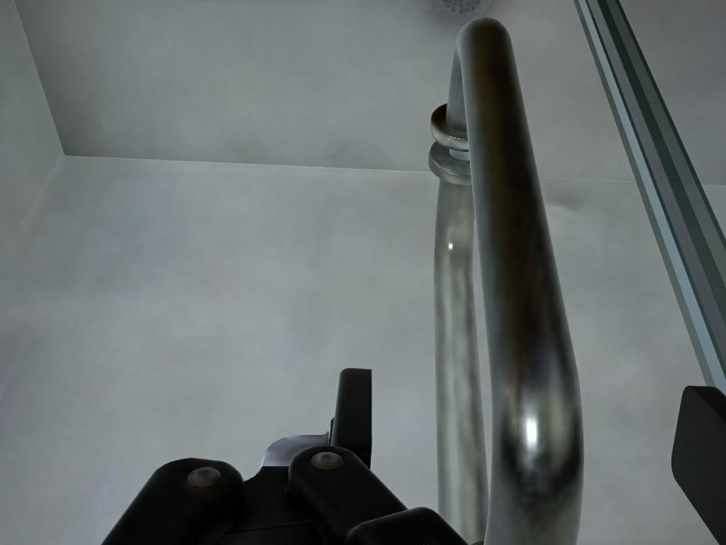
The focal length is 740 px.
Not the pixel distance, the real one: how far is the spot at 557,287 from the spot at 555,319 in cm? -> 1.2
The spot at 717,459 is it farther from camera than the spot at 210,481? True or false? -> true
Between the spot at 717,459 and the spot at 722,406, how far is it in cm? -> 1.1
